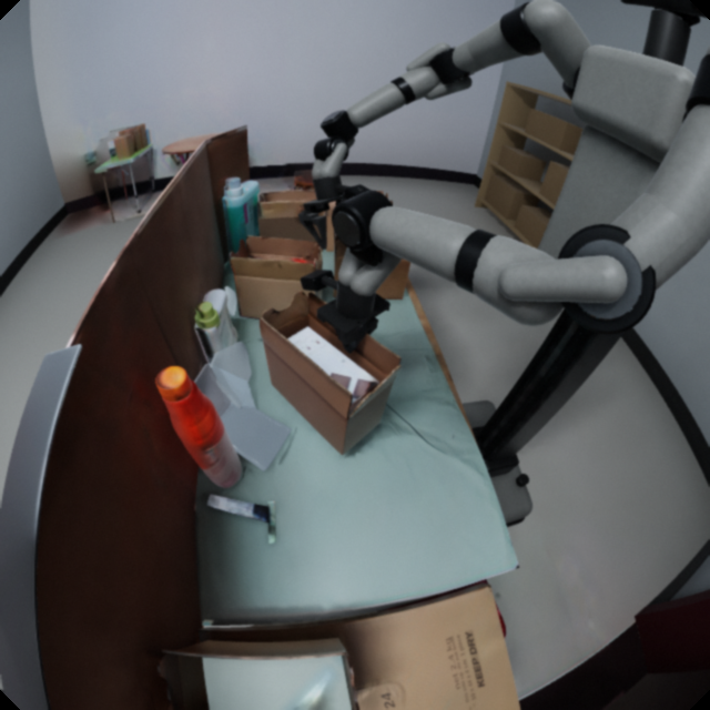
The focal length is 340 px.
Find the distance between the folded packaging seen at (241, 393) and the camera. (in mm)
673 mm.

The red plastic bottle seen at (198, 438) — depth, in mm?
That's 434 mm.

Estimate the distance between the camera and pixel (452, 507). (in mm)
About 597 mm.

If I'm looking through this camera, how far away is pixel (269, 577), in mm?
It's roughly 481 mm from the lens.

How far does pixel (383, 559) lie from the point of view of this shot, in mm?
It's 523 mm away.

Next: pixel (415, 569) or pixel (232, 706), which is closer to the camera?
Pixel (232, 706) is nearer.

